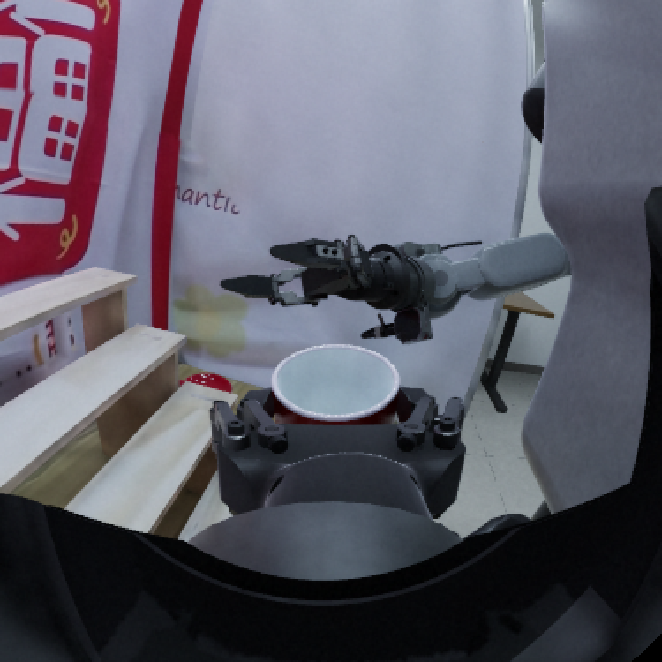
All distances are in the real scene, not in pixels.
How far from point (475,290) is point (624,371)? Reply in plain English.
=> Roughly 14.7 inches in a straight line.
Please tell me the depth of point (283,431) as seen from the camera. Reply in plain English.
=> I'd estimate 4.9 inches.
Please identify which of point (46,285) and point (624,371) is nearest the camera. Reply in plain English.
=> Point (624,371) is in front.
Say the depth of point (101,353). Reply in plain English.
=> Approximately 11.5 inches.
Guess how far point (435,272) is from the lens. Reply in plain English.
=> Point (435,272) sits about 17.7 inches away.
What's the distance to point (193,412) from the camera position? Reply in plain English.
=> Somewhere near 13.4 inches.
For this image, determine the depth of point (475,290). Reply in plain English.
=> Roughly 19.2 inches.
